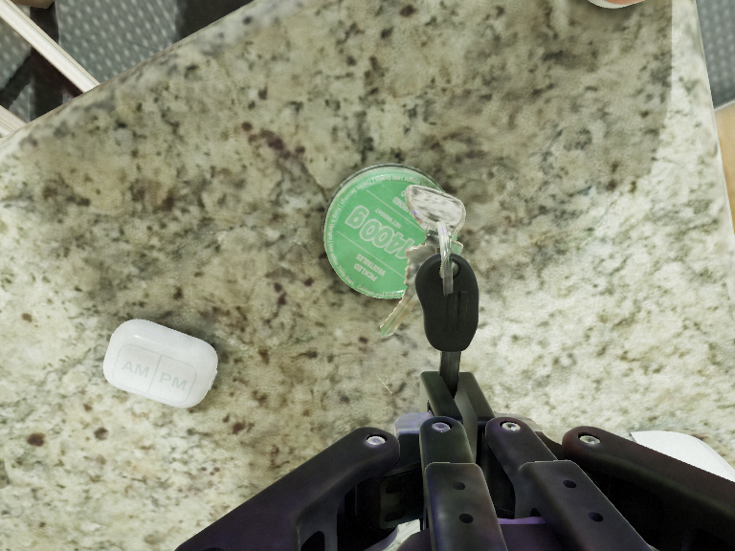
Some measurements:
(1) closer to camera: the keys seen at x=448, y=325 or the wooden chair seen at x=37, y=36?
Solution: keys
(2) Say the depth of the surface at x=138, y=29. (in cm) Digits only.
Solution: 105.5
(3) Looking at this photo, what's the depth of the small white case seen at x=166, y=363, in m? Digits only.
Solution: 0.252
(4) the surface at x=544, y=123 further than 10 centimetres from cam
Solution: yes
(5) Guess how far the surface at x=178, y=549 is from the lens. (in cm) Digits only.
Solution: 7.9
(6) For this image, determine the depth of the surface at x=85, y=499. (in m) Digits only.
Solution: 0.313
